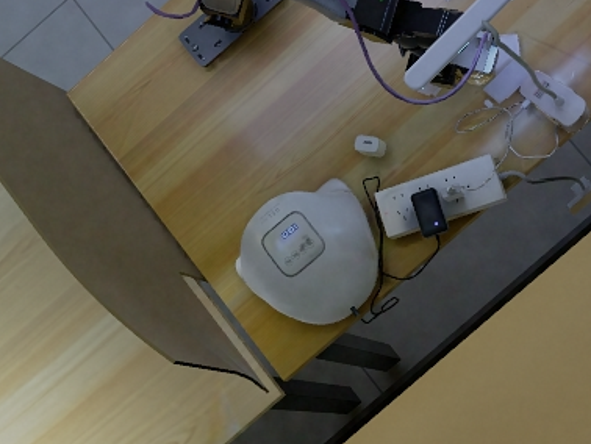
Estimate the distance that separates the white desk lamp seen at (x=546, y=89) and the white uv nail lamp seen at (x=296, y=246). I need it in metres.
~0.43 m
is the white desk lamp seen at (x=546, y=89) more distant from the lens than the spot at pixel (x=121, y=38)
no
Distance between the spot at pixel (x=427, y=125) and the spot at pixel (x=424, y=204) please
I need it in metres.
~0.15 m
